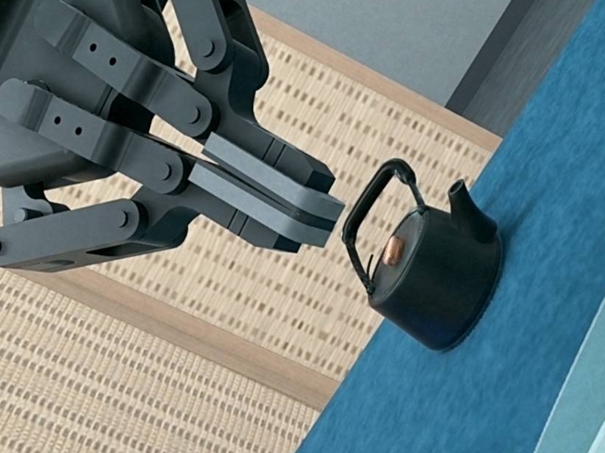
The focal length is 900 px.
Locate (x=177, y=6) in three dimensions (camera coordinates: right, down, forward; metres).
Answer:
(-0.035, -0.062, 0.254)

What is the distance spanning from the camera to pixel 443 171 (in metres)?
1.43

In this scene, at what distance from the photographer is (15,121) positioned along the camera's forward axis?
0.27 m

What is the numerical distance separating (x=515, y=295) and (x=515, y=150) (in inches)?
6.24

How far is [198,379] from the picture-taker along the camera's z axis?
1.39m

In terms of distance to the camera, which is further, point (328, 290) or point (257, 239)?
point (328, 290)

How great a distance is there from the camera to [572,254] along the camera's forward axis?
490 mm

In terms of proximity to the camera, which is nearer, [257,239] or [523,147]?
[257,239]

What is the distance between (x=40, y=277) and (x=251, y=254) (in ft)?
1.06

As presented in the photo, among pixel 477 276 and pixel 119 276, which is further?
pixel 119 276

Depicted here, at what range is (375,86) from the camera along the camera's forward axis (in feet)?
4.58

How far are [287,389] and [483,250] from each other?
91.6cm

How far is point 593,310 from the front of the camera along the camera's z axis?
0.44m

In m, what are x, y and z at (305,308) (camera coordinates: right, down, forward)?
(0.004, 0.132, 1.445)

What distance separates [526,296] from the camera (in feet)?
1.70

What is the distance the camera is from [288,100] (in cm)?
138.8

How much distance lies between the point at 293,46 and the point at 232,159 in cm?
116.1
